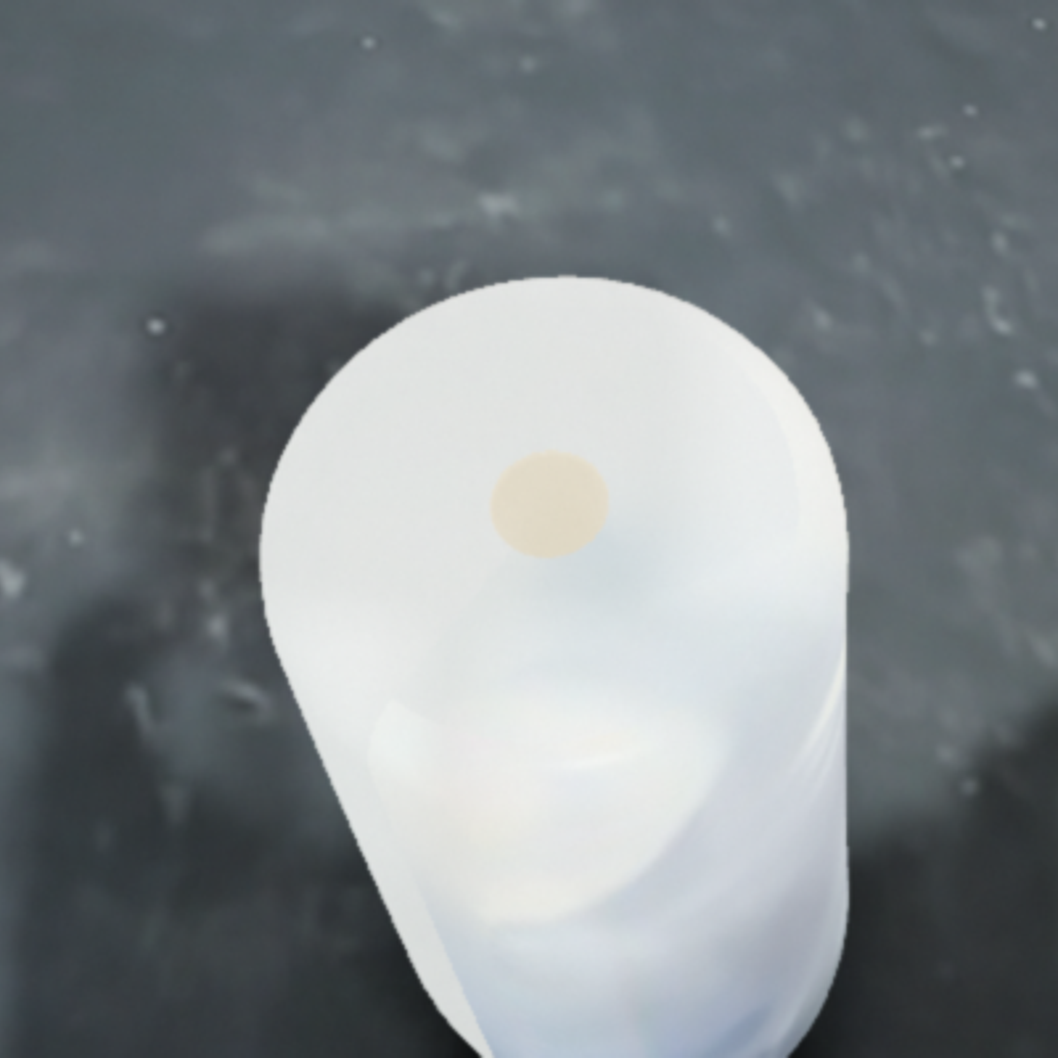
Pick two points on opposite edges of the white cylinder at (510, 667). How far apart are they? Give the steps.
Real size ≈ 5.5 cm
Endpoints: (283, 667), (845, 667)
Size in the image = 845 - 283 = 562 px
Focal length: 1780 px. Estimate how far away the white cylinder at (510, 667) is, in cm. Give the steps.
Distance from the camera = focal length × real size / size in the image = 1780 × 5.5 / 562 = 17.4 cm
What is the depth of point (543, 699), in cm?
16.6
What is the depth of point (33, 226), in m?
0.287
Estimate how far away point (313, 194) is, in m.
0.289
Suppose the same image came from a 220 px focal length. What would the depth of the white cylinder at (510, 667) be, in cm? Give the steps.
Distance from the camera = focal length × real size / size in the image = 220 × 5.5 / 562 = 2.2 cm
